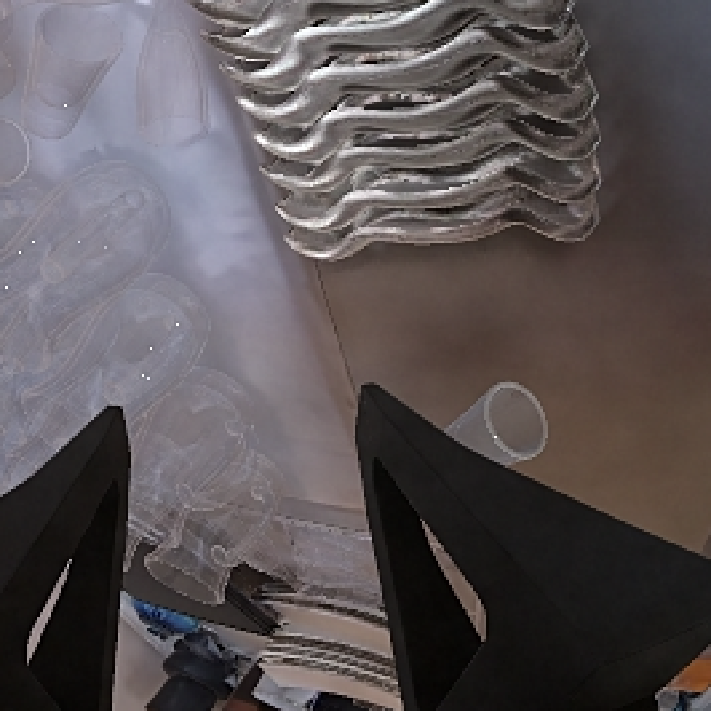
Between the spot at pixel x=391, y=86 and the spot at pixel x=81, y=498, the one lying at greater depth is the spot at pixel x=391, y=86.
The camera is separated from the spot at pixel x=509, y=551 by 0.058 m.
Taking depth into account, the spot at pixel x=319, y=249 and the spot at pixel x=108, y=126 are 0.106 m apart.
